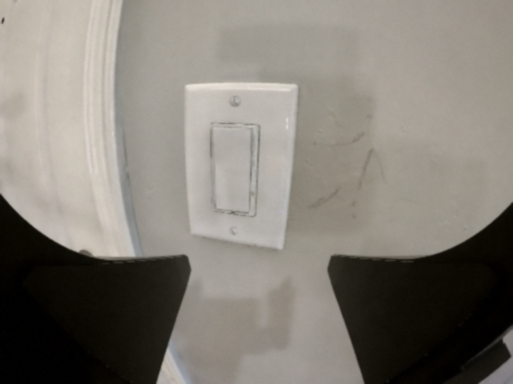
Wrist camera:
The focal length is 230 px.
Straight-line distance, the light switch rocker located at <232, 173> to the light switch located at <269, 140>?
approx 3 cm
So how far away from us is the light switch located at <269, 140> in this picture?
I'd estimate 15 cm.
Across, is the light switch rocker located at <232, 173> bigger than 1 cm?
Yes
